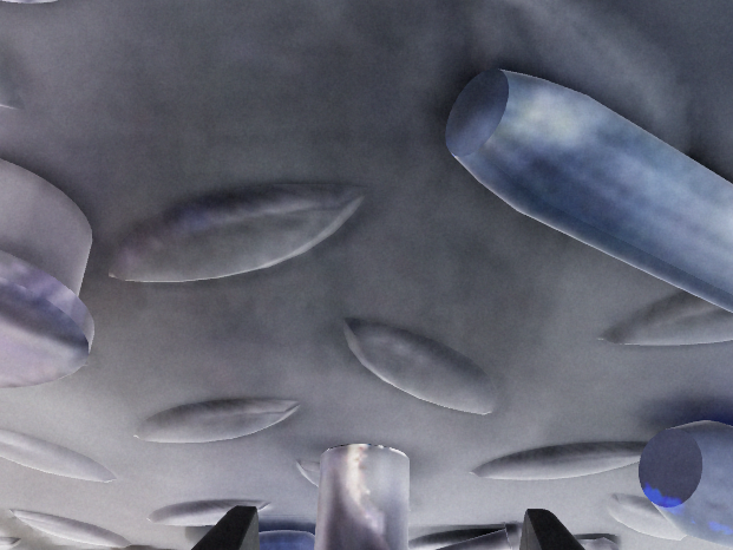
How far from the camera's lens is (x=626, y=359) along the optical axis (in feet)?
0.305

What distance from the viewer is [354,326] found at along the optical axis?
0.290 ft

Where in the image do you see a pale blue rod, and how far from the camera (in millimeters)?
(658,220), 58 millimeters

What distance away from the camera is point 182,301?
0.087m

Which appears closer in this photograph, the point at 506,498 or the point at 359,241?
the point at 359,241

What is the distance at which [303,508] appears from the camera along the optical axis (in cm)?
15.0

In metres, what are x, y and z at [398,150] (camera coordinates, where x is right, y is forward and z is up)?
(0.002, 0.064, 0.009)

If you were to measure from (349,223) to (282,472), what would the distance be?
7.0 cm

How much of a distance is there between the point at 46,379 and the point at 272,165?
29 millimetres

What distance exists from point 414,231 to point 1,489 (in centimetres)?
11.0

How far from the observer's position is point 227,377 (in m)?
0.103

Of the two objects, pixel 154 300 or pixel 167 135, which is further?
pixel 154 300

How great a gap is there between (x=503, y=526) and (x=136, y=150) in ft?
0.362

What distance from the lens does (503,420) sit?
11.0 centimetres

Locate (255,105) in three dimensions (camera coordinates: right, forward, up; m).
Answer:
(-0.008, 0.061, 0.012)

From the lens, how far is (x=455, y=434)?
115mm

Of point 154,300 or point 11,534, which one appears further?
point 11,534

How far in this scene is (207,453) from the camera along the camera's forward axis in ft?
0.419
